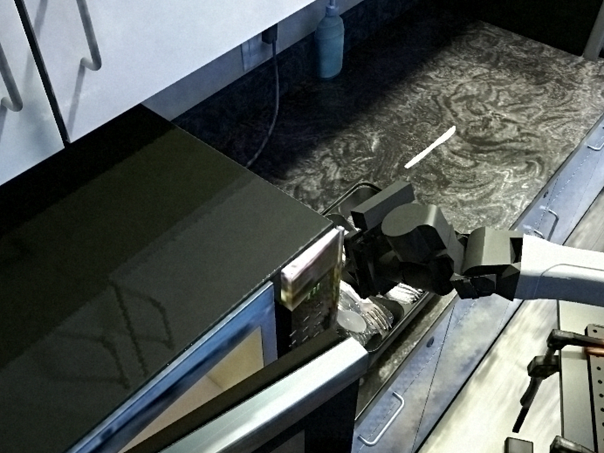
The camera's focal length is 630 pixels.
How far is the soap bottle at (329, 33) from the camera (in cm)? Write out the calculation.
Real span ~ 18.0 cm
Opposite edges: (329, 2), (329, 79)
Span in the image = 79 - 2 = 77 px
Distance = focal length * real span / span in the image = 630 * 18.0 / 77 = 147.3 cm
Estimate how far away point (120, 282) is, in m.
0.65
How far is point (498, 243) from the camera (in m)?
0.76
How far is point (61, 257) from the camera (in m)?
0.67
